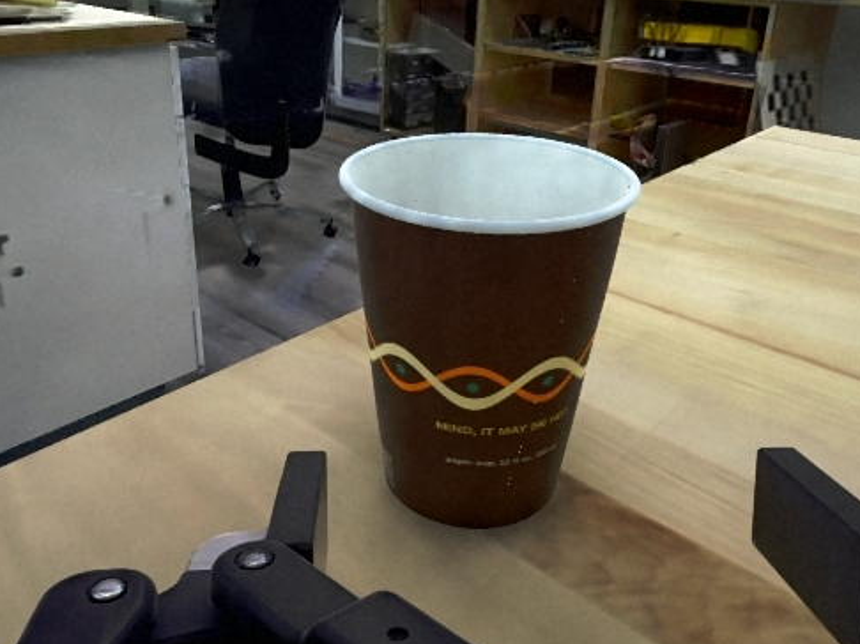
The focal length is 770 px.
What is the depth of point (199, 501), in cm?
24.8
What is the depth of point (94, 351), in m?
1.537
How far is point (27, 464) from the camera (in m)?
0.263
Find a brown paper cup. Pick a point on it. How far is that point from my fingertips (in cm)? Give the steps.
Where the fingertips would meet: pixel (530, 465), depth ~ 16.7 cm
Brown paper cup: pixel (487, 406), depth ~ 21.6 cm
Ahead = object depth - fingertip depth = 21.6 - 16.7 = 4.9 cm
Right of the fingertips ~ -0.5 cm
Down from the fingertips ~ -0.2 cm
Straight-line distance = sqrt(ahead**2 + right**2 + down**2) = sqrt(4.9**2 + (-0.5)**2 + (-0.2)**2) = 4.9 cm
